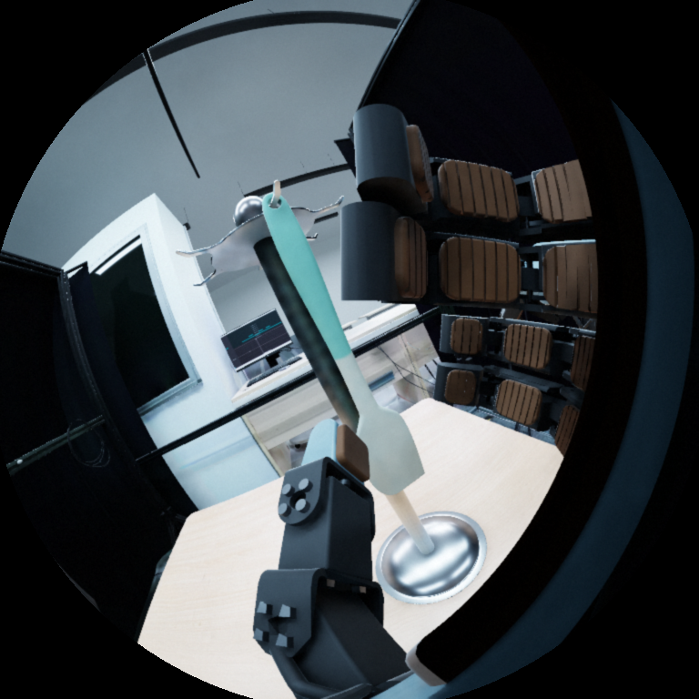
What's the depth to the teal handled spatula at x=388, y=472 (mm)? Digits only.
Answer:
147
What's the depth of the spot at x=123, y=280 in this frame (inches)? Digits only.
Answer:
45.9
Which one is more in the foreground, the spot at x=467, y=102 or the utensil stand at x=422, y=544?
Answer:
utensil stand at x=422, y=544
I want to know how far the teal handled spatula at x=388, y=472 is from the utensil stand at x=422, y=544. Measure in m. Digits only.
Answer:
0.165
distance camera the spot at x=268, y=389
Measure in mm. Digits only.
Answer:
1439
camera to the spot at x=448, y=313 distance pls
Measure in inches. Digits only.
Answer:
51.9
